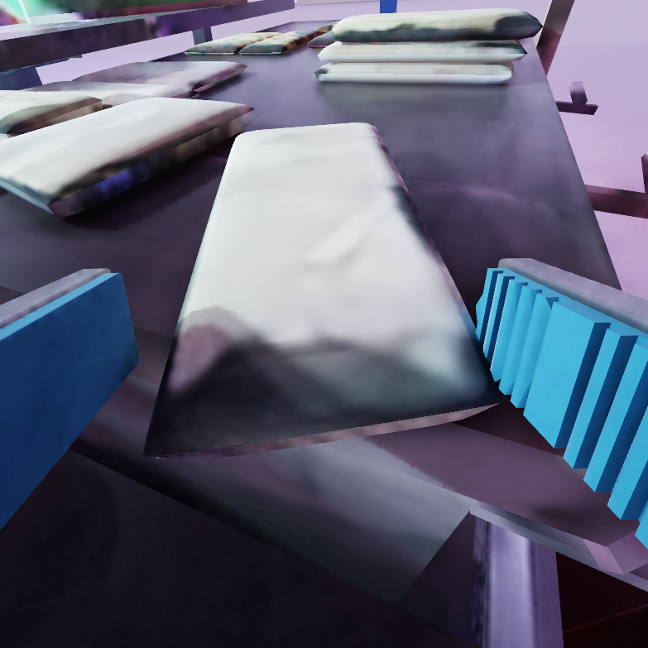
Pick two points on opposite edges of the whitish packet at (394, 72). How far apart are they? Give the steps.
Real span ~ 17.0 cm
Edges: (313, 73), (513, 72)
Span in pixels = sqrt((513 - 313)**2 + (73 - 72)**2) = 200 px
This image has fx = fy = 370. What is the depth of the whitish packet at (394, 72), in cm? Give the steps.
Distance = focal length * real span / span in pixels = 370 * 17.0 / 200 = 31.4 cm
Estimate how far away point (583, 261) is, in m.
0.12
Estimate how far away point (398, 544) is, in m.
0.18
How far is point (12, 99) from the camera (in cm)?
27.6
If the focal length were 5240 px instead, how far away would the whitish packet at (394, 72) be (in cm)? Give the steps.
Distance = focal length * real span / span in pixels = 5240 * 17.0 / 200 = 445.4 cm
